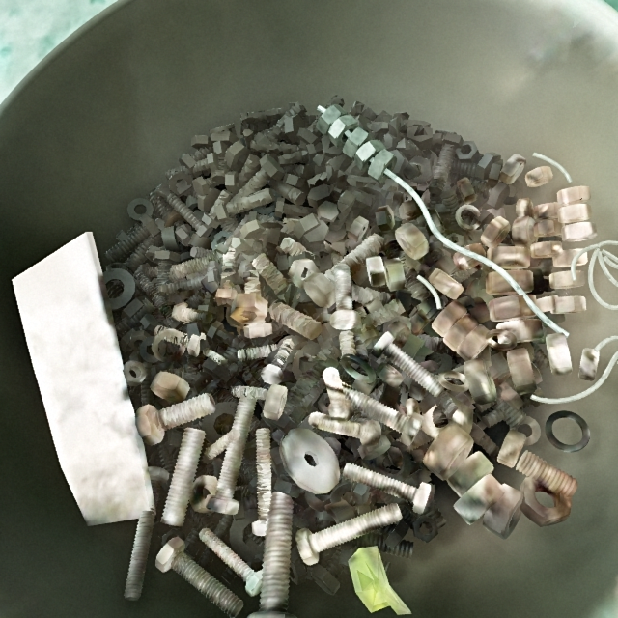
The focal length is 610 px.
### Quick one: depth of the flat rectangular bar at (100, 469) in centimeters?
Around 27.3 centimeters.

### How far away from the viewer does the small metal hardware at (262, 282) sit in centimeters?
Maybe 31.5 centimeters.

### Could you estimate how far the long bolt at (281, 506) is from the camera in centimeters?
Roughly 26.4 centimeters.

